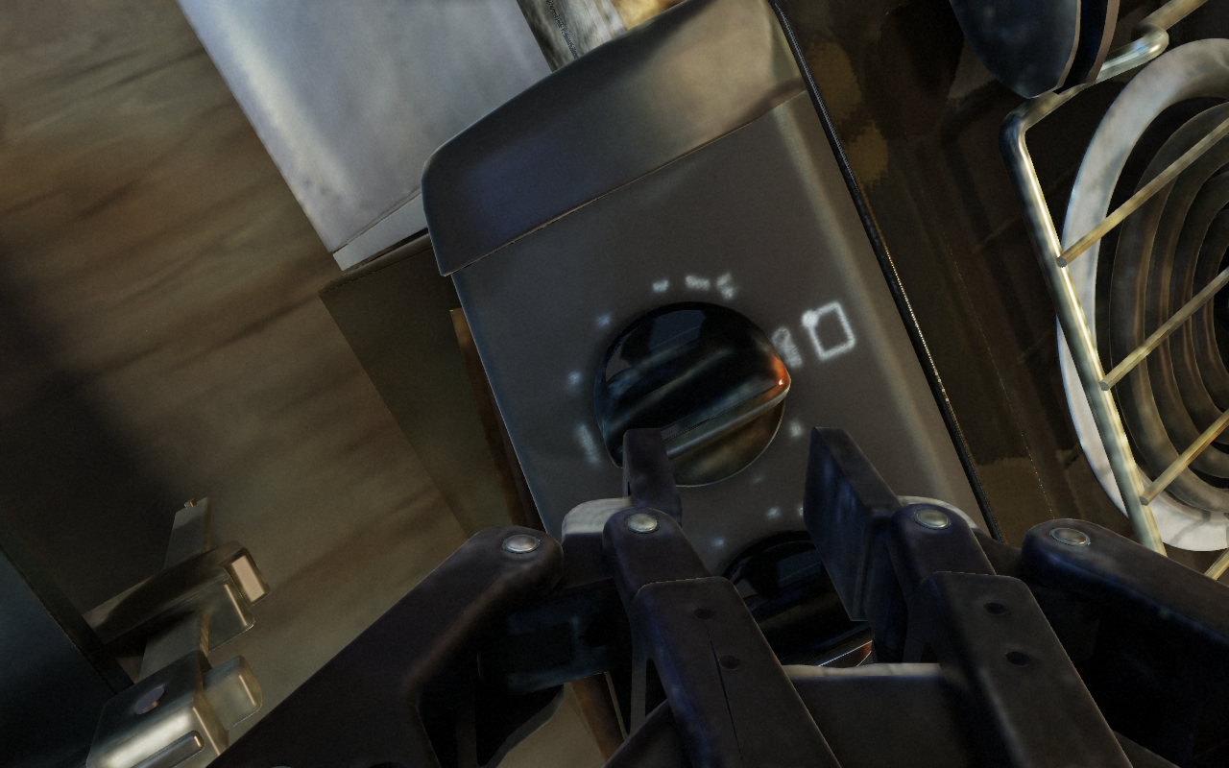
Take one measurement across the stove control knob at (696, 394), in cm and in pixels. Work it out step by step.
Physical span: about 5.3 cm
Endpoints: (600, 363), (780, 422)
Span in the image = sqrt((780 - 600)^2 + (422 - 363)^2) = 189 px
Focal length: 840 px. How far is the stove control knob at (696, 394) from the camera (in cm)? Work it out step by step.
Distance = focal length * physical span / span in the image = 840 * 5.3 / 189 = 23.6 cm
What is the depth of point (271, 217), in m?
0.98
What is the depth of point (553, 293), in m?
0.23
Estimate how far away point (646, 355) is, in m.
0.23
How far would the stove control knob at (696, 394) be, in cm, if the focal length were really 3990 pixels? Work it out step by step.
Distance = focal length * physical span / span in the image = 3990 * 5.3 / 189 = 111.9 cm
